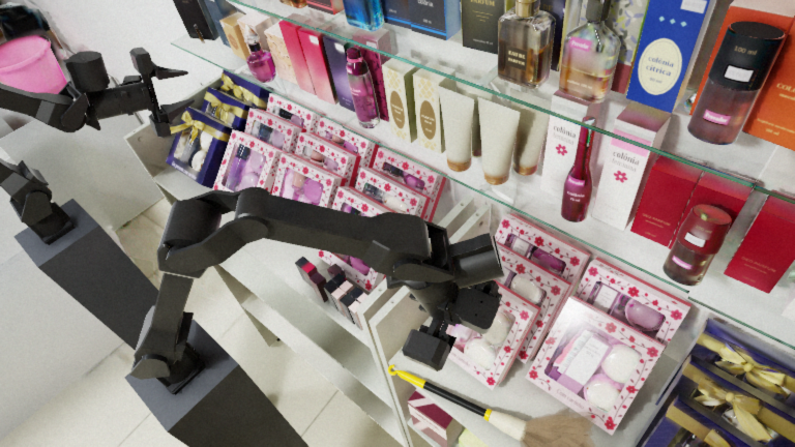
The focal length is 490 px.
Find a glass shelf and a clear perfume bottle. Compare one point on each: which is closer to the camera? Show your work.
Glass shelf: at (631, 251), depth ≈ 71.5 cm
Clear perfume bottle: at (583, 45), depth ≈ 57.2 cm
Compare the depths: 57.2 < 71.5
Closer: clear perfume bottle
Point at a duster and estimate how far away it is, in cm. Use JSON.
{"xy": [581, 425], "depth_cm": 77.8}
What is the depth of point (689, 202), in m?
0.634
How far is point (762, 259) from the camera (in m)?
0.615
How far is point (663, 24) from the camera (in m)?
0.524
